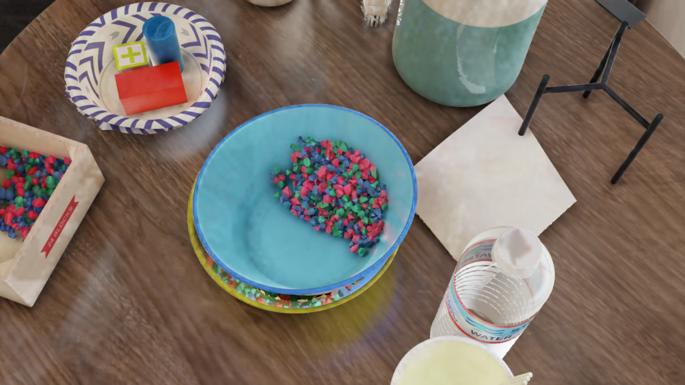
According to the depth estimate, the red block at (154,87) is 0.73 m from the camera.
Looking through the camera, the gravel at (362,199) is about 0.66 m away.
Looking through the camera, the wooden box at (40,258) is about 0.65 m away.
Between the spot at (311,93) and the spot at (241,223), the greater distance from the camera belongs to the spot at (311,93).
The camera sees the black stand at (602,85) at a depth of 0.68 m.
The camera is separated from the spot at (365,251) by 0.65 m.
